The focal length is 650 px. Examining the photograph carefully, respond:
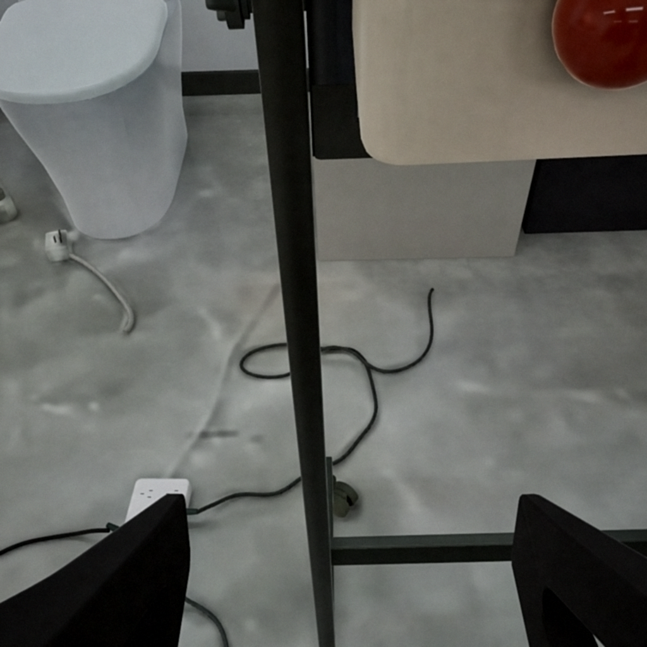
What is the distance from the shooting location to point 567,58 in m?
0.15

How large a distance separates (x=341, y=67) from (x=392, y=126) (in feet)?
0.34

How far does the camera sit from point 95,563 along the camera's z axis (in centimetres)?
7.5

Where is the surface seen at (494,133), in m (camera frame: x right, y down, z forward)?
(0.048, -0.053, 0.182)

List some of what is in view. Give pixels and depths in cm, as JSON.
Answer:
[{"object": "dark metal board stand", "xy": [323, 498], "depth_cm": 51.2}, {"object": "black power cord", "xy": [91, 531], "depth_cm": 101.8}, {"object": "white plug", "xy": [53, 247], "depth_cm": 150.8}]

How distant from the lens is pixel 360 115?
19.7 centimetres

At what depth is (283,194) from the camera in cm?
30.7

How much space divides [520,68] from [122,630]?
0.16 metres

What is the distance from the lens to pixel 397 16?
16.0 centimetres

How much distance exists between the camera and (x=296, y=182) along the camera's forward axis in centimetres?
30.1

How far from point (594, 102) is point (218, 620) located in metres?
0.94

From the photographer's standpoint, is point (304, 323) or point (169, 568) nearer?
point (169, 568)

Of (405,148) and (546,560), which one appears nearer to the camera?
(546,560)

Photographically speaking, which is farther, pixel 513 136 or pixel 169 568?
pixel 513 136

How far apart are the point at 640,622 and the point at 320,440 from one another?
15.41 inches

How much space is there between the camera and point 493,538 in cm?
61.2

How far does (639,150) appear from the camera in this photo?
7.36 inches

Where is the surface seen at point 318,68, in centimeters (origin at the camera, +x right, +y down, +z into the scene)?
(-0.2, -10.7, 27.3)
